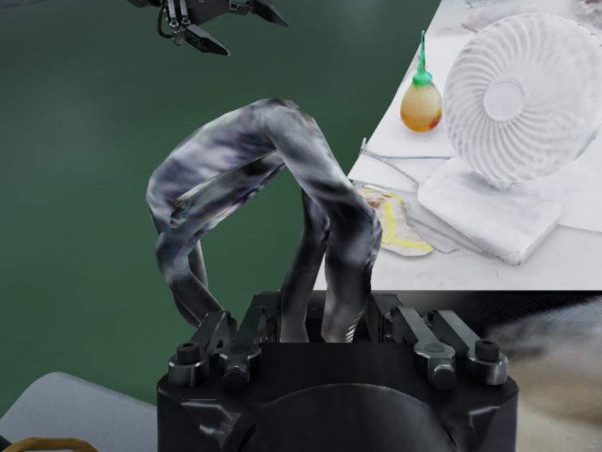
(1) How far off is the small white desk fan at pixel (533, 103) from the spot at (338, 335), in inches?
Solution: about 11.6 in
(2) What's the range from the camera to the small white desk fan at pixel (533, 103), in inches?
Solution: about 15.4 in
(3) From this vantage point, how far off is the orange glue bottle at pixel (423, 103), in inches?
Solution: about 23.5 in
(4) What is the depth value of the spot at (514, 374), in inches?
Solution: about 10.5 in
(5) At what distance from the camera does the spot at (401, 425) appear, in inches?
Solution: about 3.1 in
